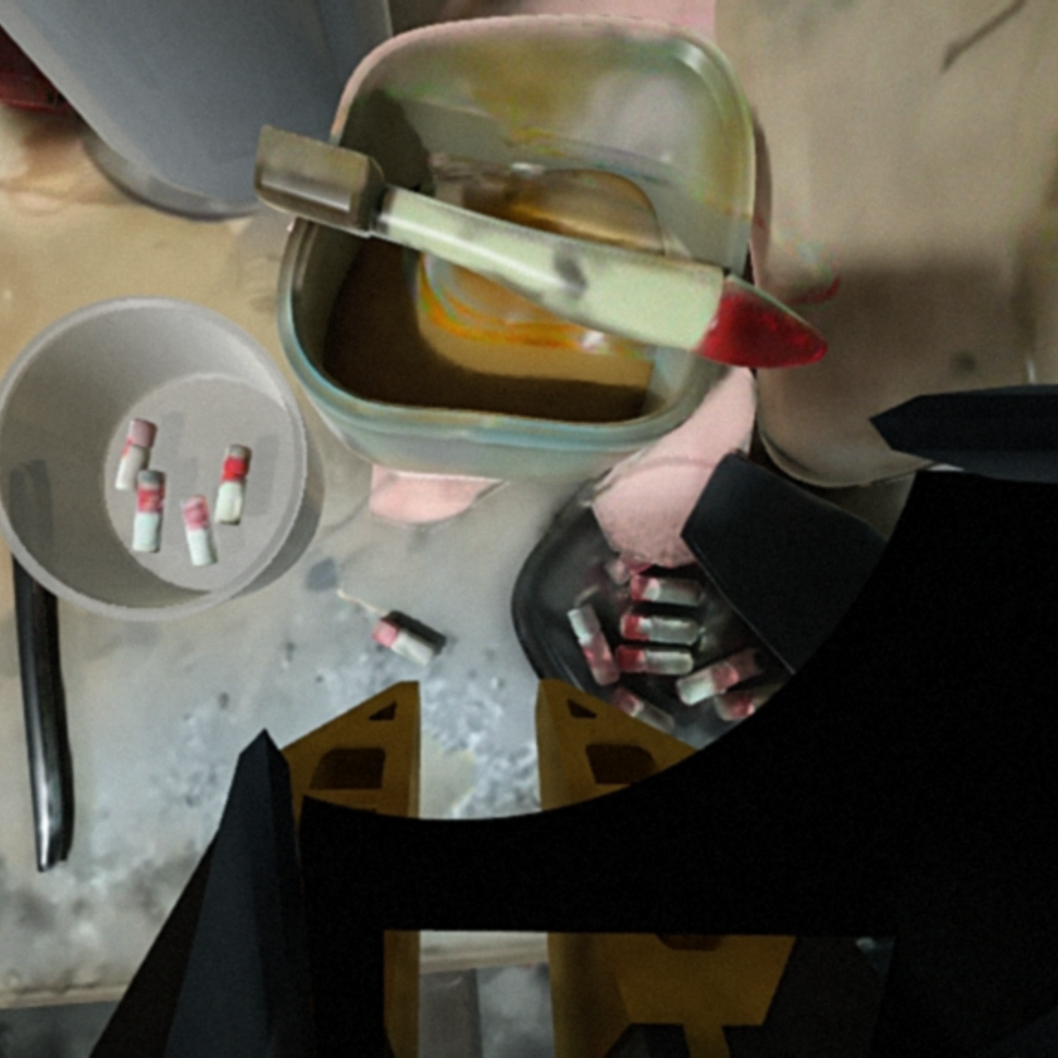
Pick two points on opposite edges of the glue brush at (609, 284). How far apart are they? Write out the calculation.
Real size ≈ 13.2 cm
Edge pixels: (255, 171), (824, 353)
Size in pixels = sqrt((824 - 255)^2 + (353 - 171)^2) = 597 px
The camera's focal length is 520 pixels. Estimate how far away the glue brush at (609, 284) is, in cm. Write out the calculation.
Depth = focal length * real size / size in pixels = 520 * 13.2 / 597 = 11.5 cm
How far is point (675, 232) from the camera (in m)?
0.166
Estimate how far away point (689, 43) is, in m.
0.133
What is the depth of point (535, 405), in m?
0.169
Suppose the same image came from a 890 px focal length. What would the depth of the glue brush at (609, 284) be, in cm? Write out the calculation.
Depth = focal length * real size / size in pixels = 890 * 13.2 / 597 = 19.7 cm
